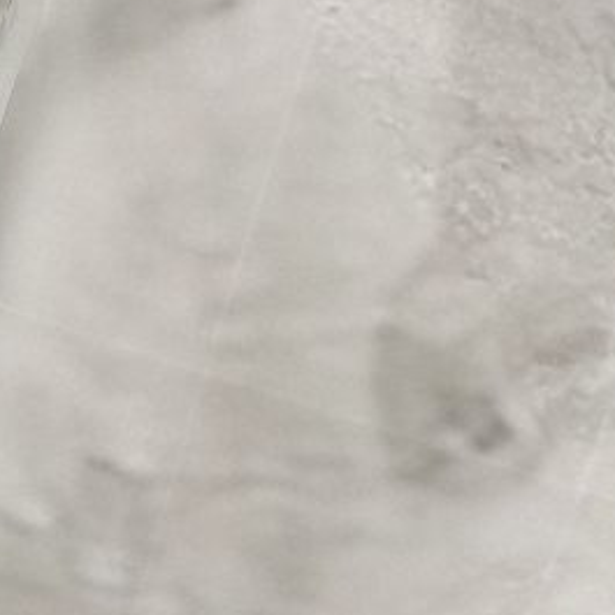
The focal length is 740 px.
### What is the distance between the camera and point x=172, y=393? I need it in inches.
About 4.2 inches.

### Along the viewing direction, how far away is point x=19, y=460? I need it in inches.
About 4.2 inches.

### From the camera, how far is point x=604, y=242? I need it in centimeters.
About 10.6 centimeters.

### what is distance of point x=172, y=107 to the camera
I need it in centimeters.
About 10.5 centimeters.

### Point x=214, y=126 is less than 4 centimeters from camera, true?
No.

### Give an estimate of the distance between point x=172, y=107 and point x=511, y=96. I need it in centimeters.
About 5.0 centimeters.

